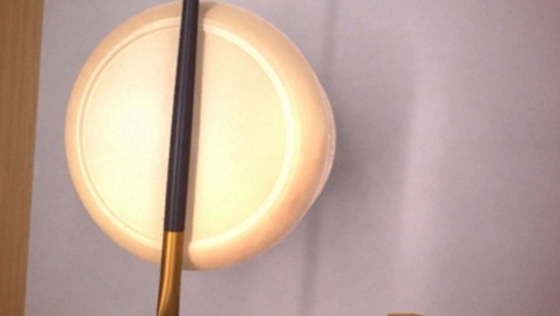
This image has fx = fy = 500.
the black brush at (176, 186) camera depth:
17.5 cm
dist the black brush at (176, 186) to the point at (289, 72):
5.6 cm
the point at (305, 267) distance from the point at (142, 156):
12.6 cm
the point at (289, 72) camera depth:
17.5 cm
Distance (the point at (324, 311), the point at (294, 255)):
3.4 cm
the point at (294, 255) range from camera:
27.5 cm
